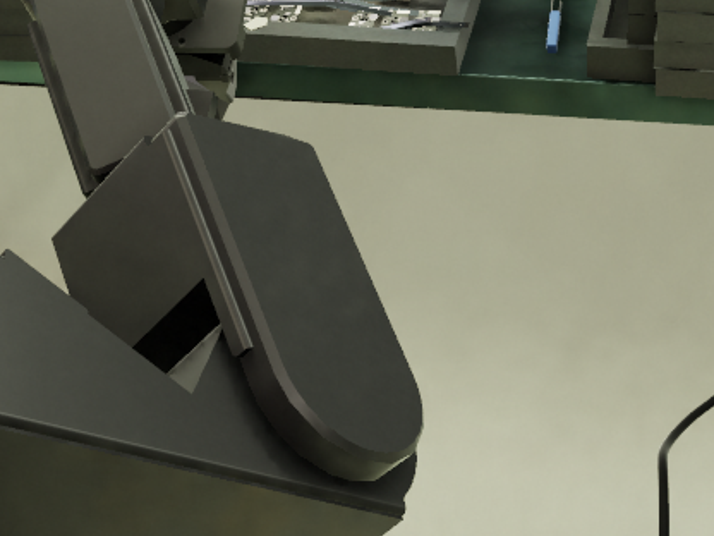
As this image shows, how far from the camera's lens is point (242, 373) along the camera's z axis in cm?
57.4

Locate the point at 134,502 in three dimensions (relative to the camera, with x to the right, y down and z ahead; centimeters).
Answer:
(-7.8, 8.3, 53.6)

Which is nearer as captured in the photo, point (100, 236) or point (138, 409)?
point (138, 409)

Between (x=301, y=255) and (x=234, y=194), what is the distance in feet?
0.120

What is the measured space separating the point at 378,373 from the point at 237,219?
0.272 feet

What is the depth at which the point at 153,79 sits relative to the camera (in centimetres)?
66.2

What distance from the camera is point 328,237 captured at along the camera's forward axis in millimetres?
633

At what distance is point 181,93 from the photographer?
66.8cm

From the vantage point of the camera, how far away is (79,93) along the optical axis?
2.182 ft

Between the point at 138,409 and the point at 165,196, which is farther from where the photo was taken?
the point at 165,196

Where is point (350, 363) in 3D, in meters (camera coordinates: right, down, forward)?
(-0.002, 0.037, 0.589)

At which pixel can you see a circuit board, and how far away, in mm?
(387, 19), 1263 mm

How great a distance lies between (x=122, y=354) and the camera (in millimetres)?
536

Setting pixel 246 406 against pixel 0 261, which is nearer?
pixel 0 261

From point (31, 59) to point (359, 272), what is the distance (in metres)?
0.756

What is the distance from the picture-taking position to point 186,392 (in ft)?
1.793

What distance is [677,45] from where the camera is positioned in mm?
1147

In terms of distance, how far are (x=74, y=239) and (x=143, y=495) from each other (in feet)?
0.509
